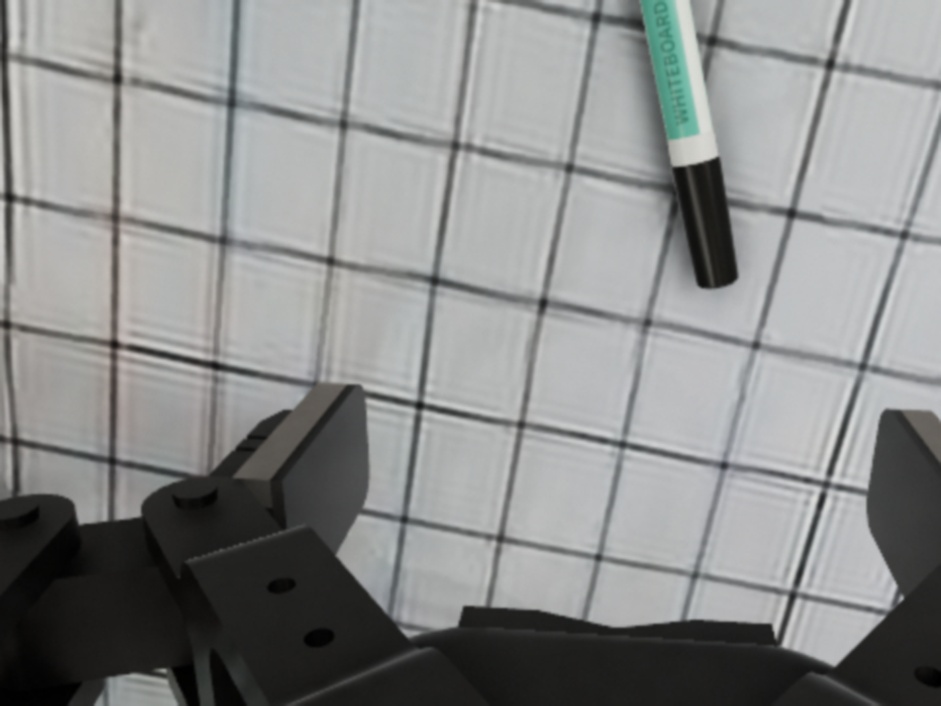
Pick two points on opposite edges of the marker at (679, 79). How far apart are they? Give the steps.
Actual size: about 1.4 cm
Endpoints: (656, 84), (703, 75)
Apparent size = sqrt((703 - 656)^2 + (84 - 75)^2) = 48 px
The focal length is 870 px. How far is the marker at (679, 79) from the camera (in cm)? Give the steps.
Depth = focal length * actual size / apparent size = 870 * 1.4 / 48 = 25.4 cm
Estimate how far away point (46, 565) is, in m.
0.094
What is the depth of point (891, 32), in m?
0.271
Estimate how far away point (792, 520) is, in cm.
32.6
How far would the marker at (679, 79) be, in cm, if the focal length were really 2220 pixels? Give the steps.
Depth = focal length * actual size / apparent size = 2220 * 1.4 / 48 = 64.8 cm
